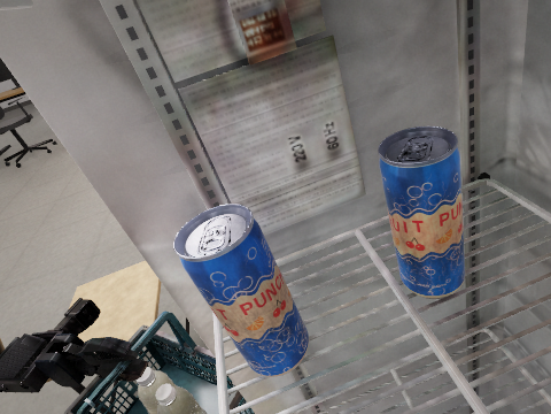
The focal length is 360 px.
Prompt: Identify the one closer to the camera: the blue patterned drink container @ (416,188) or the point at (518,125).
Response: the blue patterned drink container @ (416,188)

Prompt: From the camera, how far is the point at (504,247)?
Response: 457 mm

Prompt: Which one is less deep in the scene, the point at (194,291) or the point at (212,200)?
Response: the point at (212,200)

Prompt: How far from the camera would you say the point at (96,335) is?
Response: 1116 mm

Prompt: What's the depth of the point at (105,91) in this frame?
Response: 284 mm

